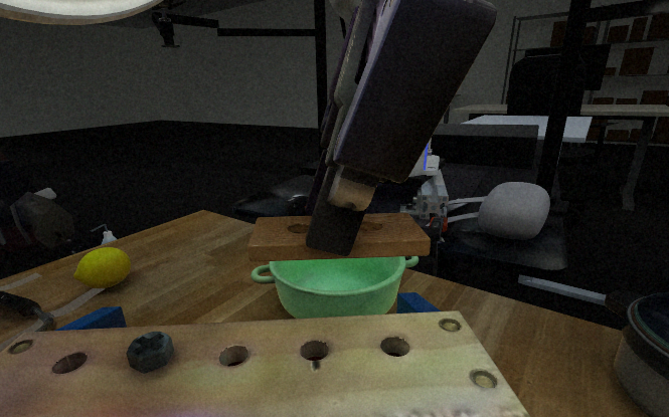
How far is the point at x=449, y=166 from me, looking through this camera, in inches? Number only. -> 42.2
What is the depth separation between the grey toy bolt at x=157, y=347 and the lamp cable at x=16, y=307, the farther of the two, in inches? Number only. -> 8.6
the depth at the yellow lemon at x=96, y=264, in inches? Number only. -> 16.7
Quick one: depth of the point at x=215, y=371, in inches? Number only. -> 6.3
Estimate how far from the lens the point at x=346, y=389 is. Measure in inches. Number only. -> 5.9
Taking depth into account, what's the distance between the lamp cable at x=16, y=307 and the grey toy bolt at x=157, y=347, in inches? Number only. -> 14.1
Please report how much more distance separates the camera from the point at x=189, y=277 than from the point at x=344, y=404. Measure in inches. Number only. -> 13.0
